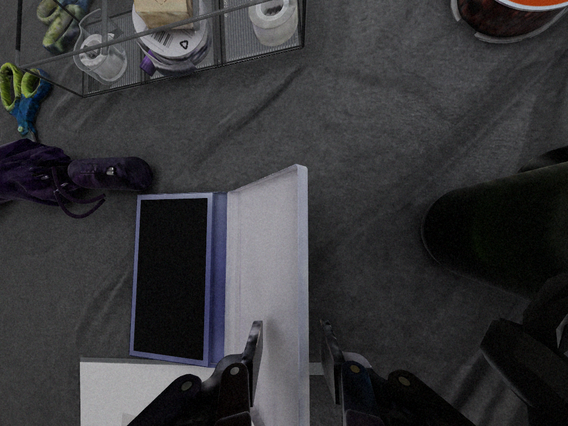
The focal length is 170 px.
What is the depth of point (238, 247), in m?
0.189
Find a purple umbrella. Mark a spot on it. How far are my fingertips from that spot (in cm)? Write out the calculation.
Where the fingertips would meet: at (290, 332), depth ≈ 12.1 cm
Purple umbrella: at (24, 172), depth ≈ 18.3 cm
Forward = object depth − fingertip depth = 18.3 − 12.1 = 6.2 cm
Right of the fingertips ≈ -28.8 cm
Down from the fingertips ≈ -13.2 cm
Straight-line distance = √(forward² + right² + down²) = √(6.2² + (-28.8)² + (-13.2)²) = 32.3 cm
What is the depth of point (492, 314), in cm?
14.6
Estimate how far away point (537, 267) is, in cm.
7.6
